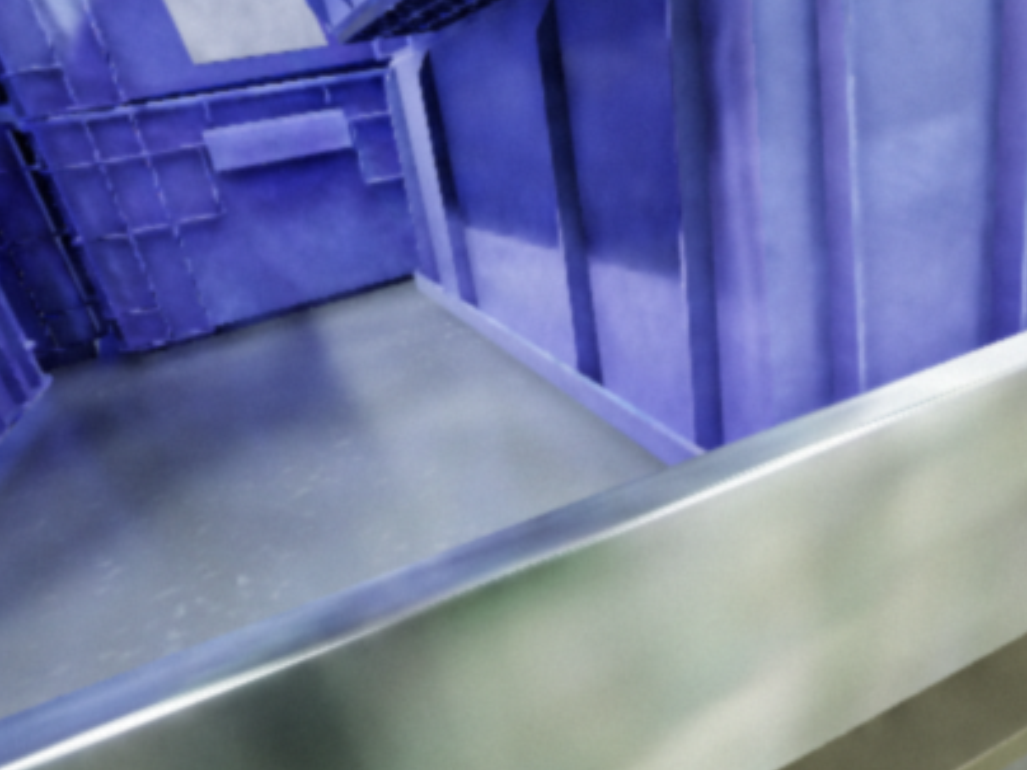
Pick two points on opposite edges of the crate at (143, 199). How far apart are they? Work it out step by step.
Physical size: about 16.9 cm
Edge pixels: (204, 94), (242, 327)
Apparent size = sqrt((242 - 204)^2 + (327 - 94)^2) = 236 px
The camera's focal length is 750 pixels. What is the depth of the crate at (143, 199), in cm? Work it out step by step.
Distance from the camera = focal length * physical size / apparent size = 750 * 16.9 / 236 = 53.7 cm
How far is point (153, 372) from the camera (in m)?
0.54
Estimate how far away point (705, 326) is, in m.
0.25
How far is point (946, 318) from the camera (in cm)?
25.2
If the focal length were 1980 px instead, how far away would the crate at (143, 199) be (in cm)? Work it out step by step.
Distance from the camera = focal length * physical size / apparent size = 1980 * 16.9 / 236 = 141.8 cm
